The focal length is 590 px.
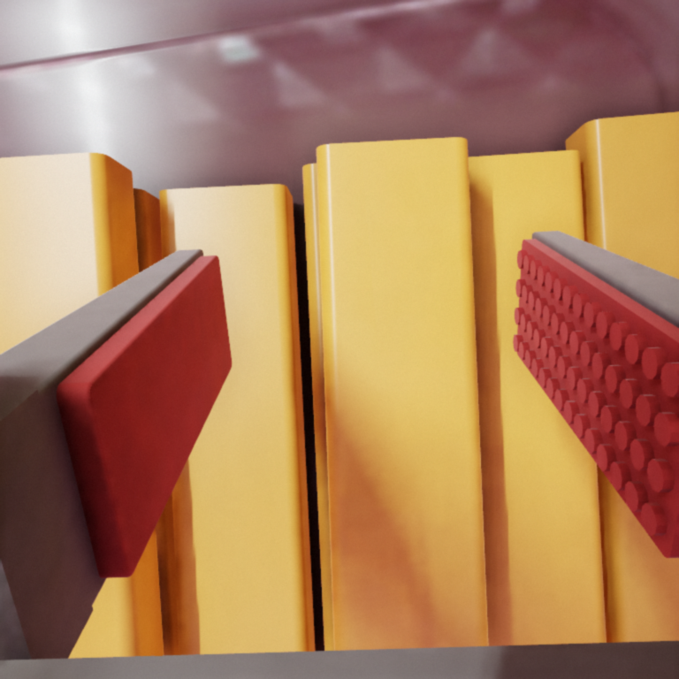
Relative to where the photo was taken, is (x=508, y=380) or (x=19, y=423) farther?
(x=508, y=380)

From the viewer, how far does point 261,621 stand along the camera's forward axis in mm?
145

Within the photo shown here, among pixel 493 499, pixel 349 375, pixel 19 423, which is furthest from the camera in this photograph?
pixel 493 499

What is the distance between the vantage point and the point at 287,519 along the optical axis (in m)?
0.144

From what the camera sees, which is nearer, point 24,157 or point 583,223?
point 24,157

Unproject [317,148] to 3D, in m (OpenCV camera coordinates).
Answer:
(-0.004, -0.040, 0.123)

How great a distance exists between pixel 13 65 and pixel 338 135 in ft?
0.304

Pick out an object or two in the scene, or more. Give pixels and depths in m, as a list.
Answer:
- loose yellow post (418, 452): 0.122 m

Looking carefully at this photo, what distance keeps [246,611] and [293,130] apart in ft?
0.411

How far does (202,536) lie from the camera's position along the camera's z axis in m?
0.145

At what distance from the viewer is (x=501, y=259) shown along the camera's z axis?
0.141 metres

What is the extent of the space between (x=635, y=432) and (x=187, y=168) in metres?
0.136

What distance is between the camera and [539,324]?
9.5cm

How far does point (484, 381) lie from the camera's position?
142 millimetres

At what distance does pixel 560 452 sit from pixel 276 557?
73 mm

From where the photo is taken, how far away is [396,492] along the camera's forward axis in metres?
0.123

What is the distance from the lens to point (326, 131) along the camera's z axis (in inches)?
6.35

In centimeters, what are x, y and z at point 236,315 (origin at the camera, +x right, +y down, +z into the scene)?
(-2.5, -0.6, 14.4)
